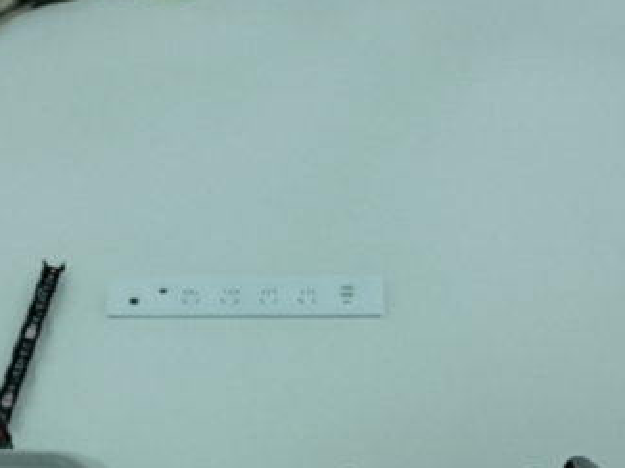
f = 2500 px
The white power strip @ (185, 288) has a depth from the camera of 2.7 m.
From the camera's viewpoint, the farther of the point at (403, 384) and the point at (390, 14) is the point at (390, 14).
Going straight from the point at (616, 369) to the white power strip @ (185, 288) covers 0.5 m.
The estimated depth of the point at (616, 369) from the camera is 2.6 m.
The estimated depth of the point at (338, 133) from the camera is 2.9 m.
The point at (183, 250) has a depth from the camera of 2.8 m.
